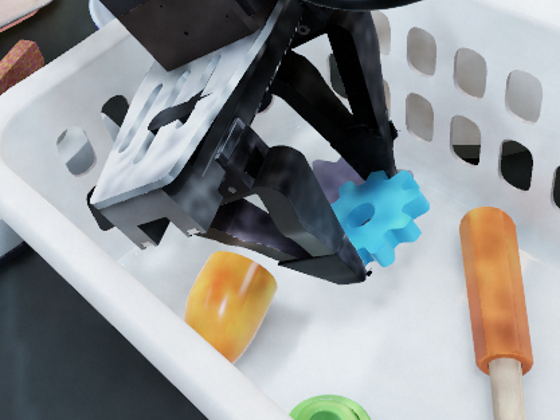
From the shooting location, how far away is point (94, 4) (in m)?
0.519

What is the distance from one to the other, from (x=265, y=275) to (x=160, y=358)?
119 mm

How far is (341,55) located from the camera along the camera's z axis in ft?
1.166

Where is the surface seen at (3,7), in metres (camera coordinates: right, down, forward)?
(-0.198, -0.146, 0.628)

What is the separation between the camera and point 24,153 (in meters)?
0.380

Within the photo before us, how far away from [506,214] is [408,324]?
0.063 m

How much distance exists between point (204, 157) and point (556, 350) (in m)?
0.171

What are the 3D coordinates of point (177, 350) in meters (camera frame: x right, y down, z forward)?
(-0.032, 0.043, 0.277)

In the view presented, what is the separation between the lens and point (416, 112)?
0.448 m

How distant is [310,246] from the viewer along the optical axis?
330mm

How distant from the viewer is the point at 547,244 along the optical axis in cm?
41.2

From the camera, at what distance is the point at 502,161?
0.457 m

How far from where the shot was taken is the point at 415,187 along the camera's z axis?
379 mm
